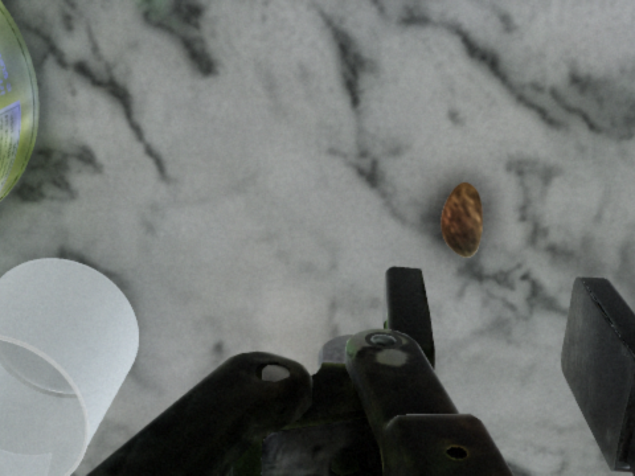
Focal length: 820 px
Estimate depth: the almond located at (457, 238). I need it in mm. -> 223
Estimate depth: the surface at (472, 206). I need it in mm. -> 221
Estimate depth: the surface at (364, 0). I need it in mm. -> 211
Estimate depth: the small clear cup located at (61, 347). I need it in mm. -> 202
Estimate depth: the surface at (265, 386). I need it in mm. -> 114
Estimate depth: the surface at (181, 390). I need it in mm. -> 254
